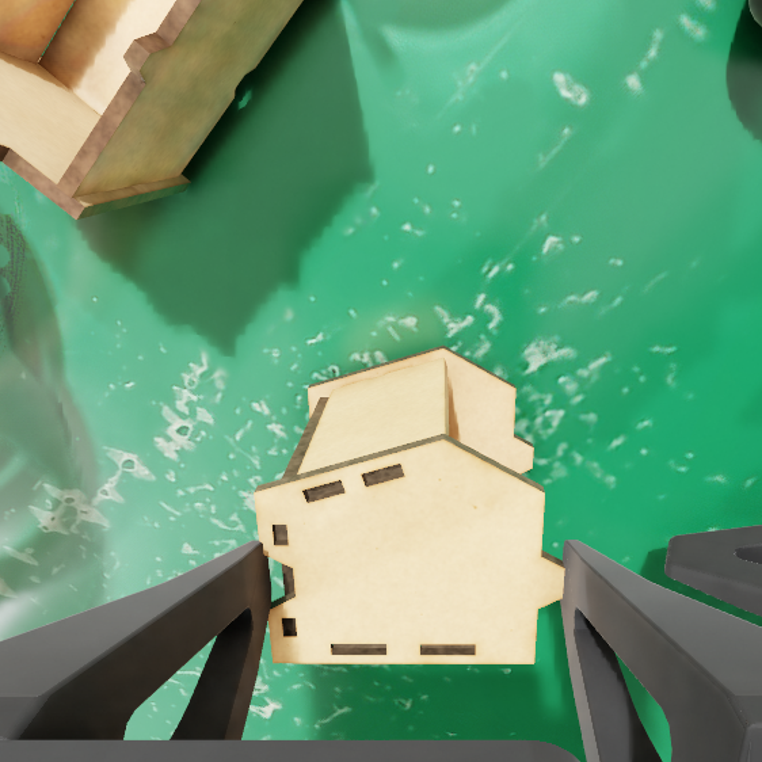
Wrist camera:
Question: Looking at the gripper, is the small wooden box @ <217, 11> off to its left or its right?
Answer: left

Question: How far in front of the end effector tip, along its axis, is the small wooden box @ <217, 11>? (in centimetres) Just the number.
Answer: 1.2

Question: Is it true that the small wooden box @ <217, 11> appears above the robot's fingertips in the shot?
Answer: yes

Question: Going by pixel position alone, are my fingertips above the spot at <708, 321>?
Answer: no

